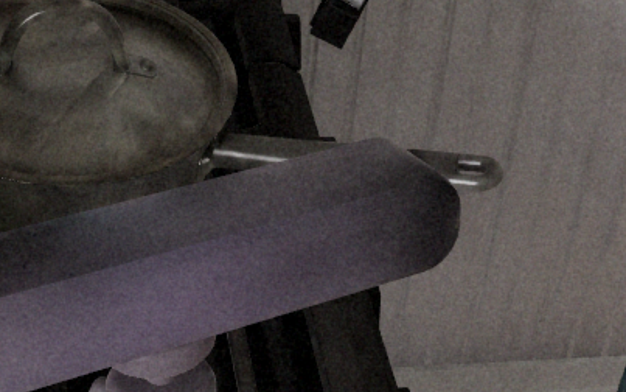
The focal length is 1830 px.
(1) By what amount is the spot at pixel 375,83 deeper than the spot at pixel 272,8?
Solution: approx. 560 millimeters
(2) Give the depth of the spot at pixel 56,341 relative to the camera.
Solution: approx. 450 millimeters
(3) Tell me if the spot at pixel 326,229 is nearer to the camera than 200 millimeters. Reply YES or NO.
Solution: NO
